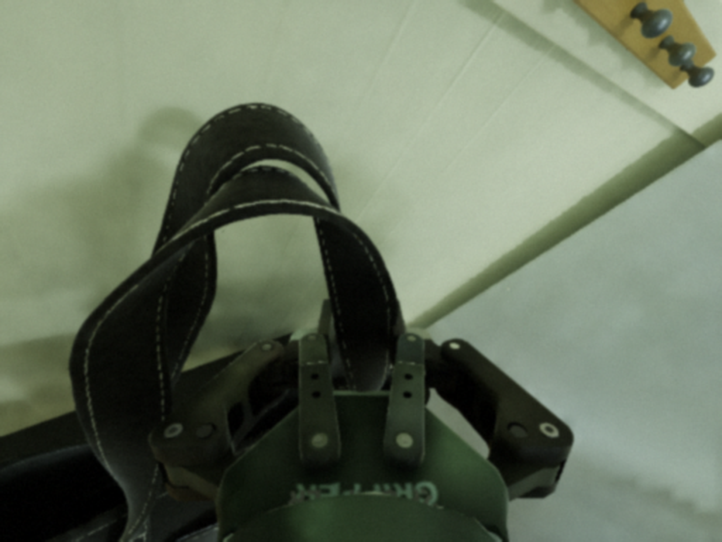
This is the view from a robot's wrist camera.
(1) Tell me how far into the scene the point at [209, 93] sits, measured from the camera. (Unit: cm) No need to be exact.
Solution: 23 cm
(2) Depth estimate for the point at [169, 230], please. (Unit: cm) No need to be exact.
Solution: 12 cm
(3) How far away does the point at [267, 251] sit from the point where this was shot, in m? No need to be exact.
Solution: 0.43 m
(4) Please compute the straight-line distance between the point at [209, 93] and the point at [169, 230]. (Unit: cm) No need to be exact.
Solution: 16 cm
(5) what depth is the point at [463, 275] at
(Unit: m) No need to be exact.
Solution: 0.90 m
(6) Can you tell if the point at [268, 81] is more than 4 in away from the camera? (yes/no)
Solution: yes
